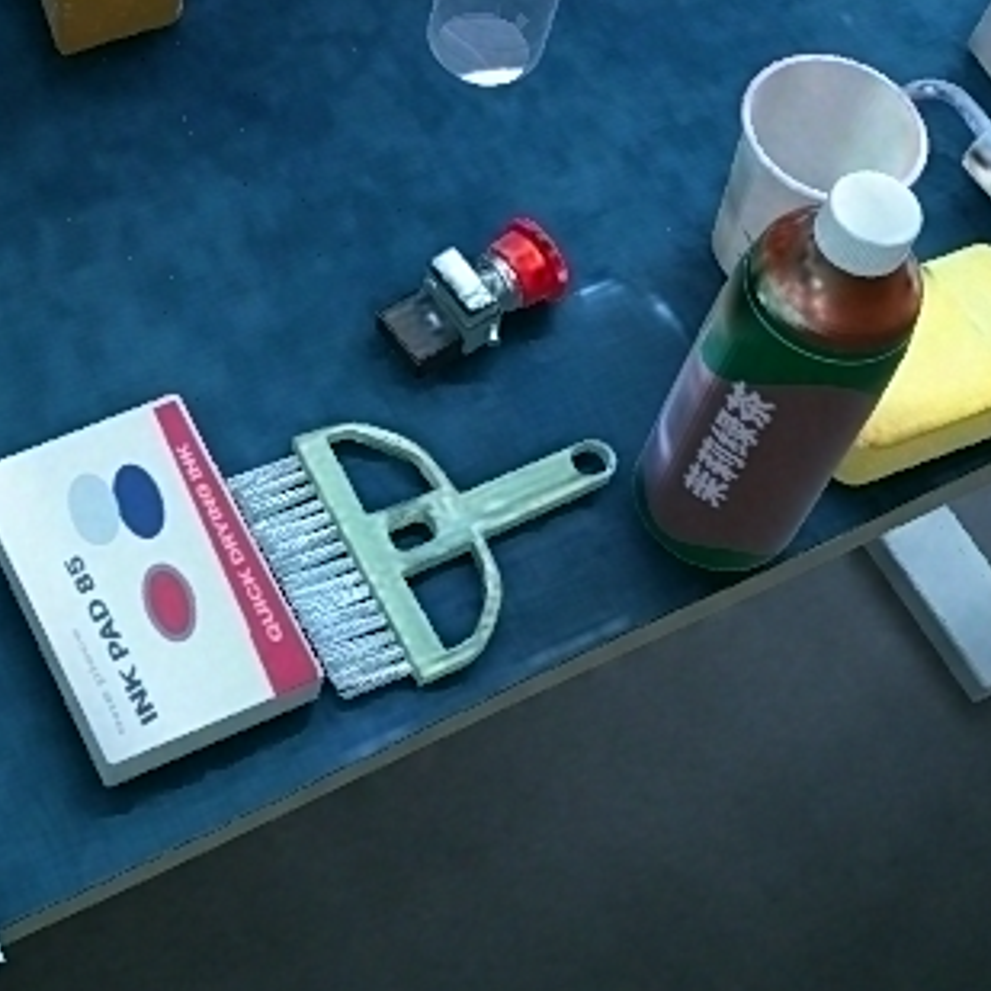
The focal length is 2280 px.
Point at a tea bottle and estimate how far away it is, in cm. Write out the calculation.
Location: (700, 479)
Endpoints: (689, 352), (857, 436)
Span in pixels = sqrt((857 - 689)**2 + (436 - 352)**2) = 188 px
Actual span ~ 6.5 cm
Depth = focal length * actual span / span in pixels = 2280 * 6.5 / 188 = 78.8 cm
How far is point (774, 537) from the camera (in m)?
0.857
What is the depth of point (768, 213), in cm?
91.4
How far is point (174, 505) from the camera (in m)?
0.862
